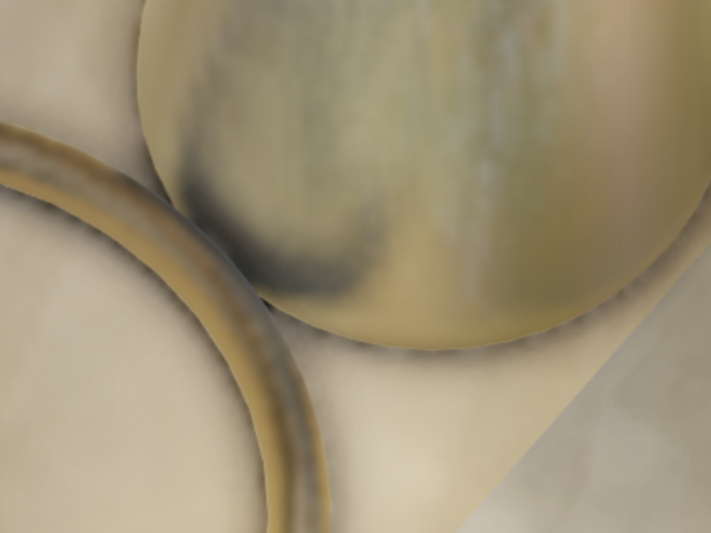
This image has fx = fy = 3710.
From the viewpoint of this photo, the spot at pixel (292, 69) is 54.9 centimetres away.
The spot at pixel (147, 259) is at a depth of 58.2 centimetres.
The spot at pixel (621, 273) appears at a camera distance of 58.0 centimetres.
From the lens, the spot at pixel (222, 532) is about 56.6 centimetres away.
The direct distance between the spot at pixel (621, 273) and the spot at pixel (222, 532) works out to 7.5 centimetres.
